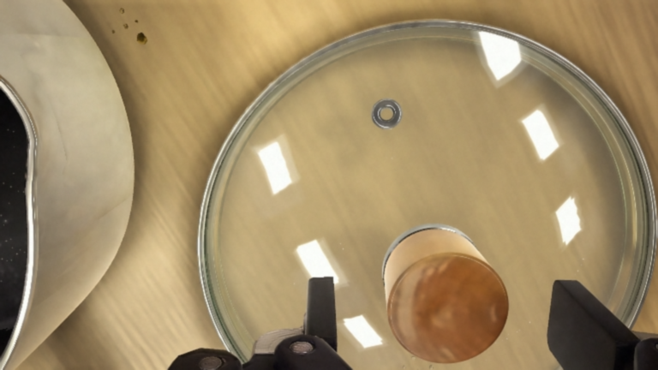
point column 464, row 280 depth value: 16.4 centimeters
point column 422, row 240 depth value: 17.9 centimeters
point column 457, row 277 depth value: 16.4 centimeters
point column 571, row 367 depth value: 15.0 centimeters
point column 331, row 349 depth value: 11.7 centimeters
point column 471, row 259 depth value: 16.3 centimeters
